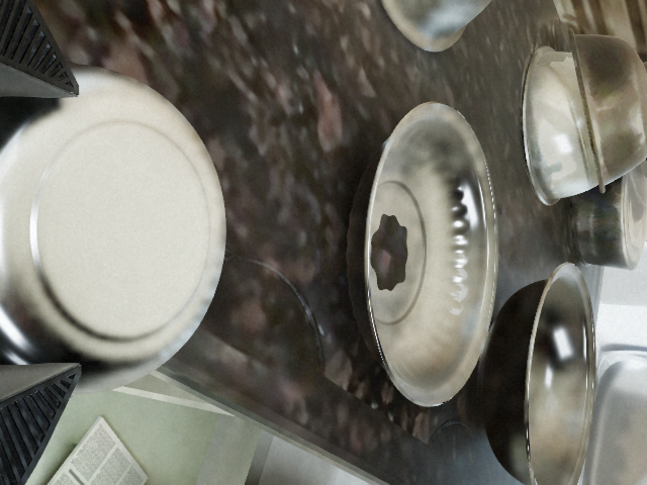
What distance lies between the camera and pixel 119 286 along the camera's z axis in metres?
0.196

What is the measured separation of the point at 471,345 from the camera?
43.1 cm

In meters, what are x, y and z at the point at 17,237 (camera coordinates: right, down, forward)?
(-0.078, -0.001, 0.171)

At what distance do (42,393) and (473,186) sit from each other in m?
0.334

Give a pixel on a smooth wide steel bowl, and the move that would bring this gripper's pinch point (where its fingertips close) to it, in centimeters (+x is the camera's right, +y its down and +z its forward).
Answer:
(548, 434), offset (27.3, 17.0, 39.2)

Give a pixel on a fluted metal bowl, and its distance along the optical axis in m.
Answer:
(430,326), 0.433 m

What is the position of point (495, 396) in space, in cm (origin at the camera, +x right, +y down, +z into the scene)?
(12.2, 10.9, 47.7)

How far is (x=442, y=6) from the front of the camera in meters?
0.407

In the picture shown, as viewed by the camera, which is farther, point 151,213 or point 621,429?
point 621,429

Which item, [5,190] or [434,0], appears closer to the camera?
[5,190]

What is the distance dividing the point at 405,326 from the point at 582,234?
39.8cm

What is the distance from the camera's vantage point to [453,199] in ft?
1.465

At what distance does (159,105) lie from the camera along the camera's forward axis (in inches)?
8.28

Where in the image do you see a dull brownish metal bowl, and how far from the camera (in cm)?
(618, 73), 57.9 cm

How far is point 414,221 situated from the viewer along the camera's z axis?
0.431 m

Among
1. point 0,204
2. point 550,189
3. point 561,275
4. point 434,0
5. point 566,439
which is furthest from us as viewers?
point 550,189

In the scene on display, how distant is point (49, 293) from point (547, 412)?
1.691ft

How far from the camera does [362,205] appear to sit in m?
0.333

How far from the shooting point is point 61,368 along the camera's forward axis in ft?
0.575
